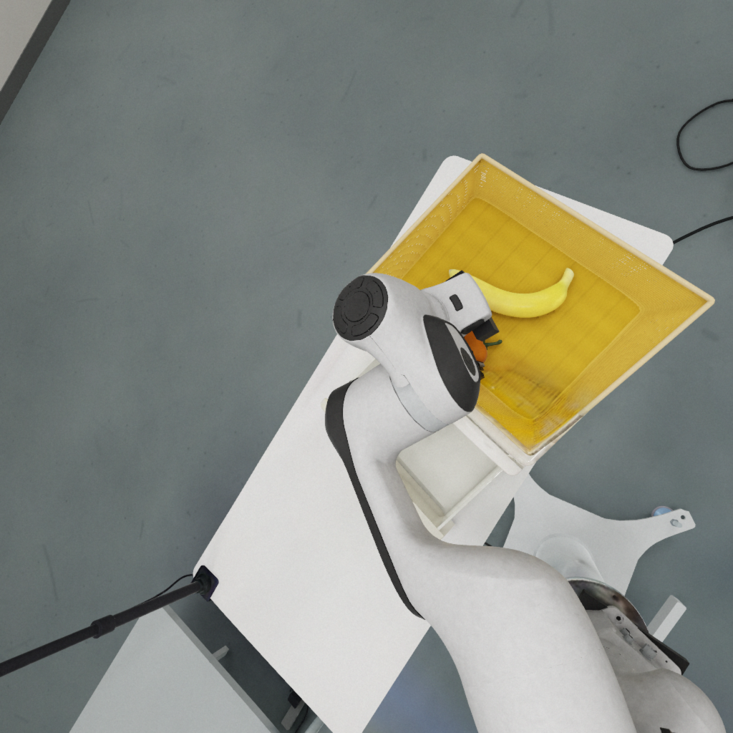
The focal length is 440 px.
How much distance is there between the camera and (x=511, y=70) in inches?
78.86

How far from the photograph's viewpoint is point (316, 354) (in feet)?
6.87

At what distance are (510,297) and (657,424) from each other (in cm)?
123.0

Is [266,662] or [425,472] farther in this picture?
[266,662]

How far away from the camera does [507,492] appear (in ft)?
3.35

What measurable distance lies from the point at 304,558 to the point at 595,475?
1107 mm

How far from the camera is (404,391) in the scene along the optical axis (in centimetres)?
44.2

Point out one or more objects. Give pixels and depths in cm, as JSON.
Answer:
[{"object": "yellow banana", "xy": [517, 306], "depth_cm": 70.9}]

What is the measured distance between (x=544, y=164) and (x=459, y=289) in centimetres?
166.7

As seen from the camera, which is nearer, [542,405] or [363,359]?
[542,405]

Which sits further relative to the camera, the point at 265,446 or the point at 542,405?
the point at 265,446

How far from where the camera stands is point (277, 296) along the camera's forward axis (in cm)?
222.4

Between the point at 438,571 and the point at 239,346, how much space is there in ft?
6.66

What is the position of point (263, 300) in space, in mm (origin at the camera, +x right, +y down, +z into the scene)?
(-525, -336, 2250)

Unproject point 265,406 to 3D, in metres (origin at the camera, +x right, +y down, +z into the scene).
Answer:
(-0.489, 0.192, 2.142)

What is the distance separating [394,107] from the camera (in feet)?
7.14

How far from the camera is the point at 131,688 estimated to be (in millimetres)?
1268

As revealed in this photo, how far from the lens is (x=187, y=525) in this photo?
2178 mm
